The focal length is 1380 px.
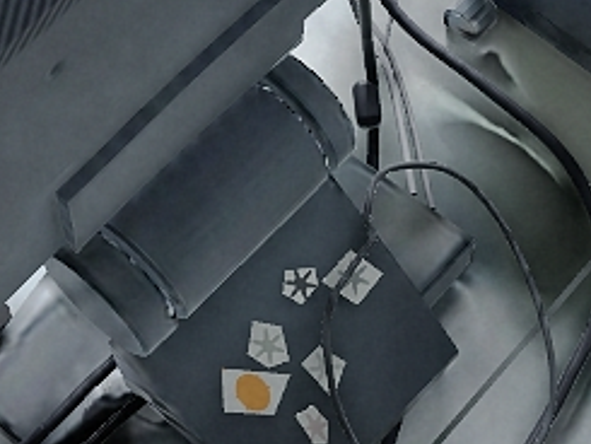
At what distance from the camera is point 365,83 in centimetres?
66.1

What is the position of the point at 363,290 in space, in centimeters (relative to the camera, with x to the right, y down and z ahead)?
(2.9, 2.9, 57.6)

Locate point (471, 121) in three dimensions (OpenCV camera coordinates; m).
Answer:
(0.087, -0.049, 0.677)

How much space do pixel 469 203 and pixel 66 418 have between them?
0.216m

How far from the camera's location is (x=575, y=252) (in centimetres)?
64.1

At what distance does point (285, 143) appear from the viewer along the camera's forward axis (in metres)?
0.509

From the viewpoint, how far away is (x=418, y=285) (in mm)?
599

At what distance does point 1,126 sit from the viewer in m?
0.356

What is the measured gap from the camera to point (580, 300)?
2.066 ft

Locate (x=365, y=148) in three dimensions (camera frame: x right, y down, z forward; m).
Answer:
(0.034, -0.036, 0.672)

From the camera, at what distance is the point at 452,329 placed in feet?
2.053

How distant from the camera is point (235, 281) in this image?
0.558 meters

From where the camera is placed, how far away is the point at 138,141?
0.437 metres
